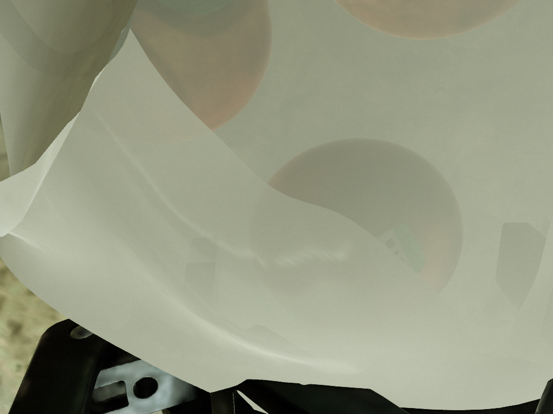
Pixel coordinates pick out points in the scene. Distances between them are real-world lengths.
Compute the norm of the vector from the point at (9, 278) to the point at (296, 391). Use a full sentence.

From the point at (9, 278) to the point at (296, 391) it is 16.2 cm.

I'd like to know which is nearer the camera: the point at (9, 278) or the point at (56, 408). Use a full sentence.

Of the point at (9, 278) and the point at (56, 408), the shallower in depth is the point at (56, 408).

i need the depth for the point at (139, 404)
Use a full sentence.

The camera is separated from the point at (139, 404) by 11.1 cm.

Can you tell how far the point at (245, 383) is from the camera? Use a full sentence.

The distance between the lens and the point at (245, 383) is 8.7 cm.

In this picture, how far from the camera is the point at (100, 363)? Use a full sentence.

The distance from the camera to the point at (100, 363) comes out to 10.0 cm.

